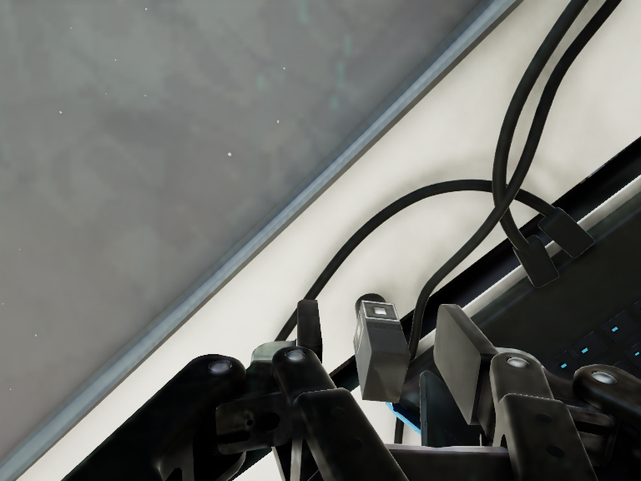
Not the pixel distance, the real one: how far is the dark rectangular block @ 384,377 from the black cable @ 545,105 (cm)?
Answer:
15.2
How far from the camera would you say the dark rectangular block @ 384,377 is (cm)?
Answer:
25.0
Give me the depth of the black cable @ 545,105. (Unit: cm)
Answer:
23.0
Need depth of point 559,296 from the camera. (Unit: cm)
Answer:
27.4
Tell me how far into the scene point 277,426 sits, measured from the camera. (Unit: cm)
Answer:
11.7
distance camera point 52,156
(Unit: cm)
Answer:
25.9
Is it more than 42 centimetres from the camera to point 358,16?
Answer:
no
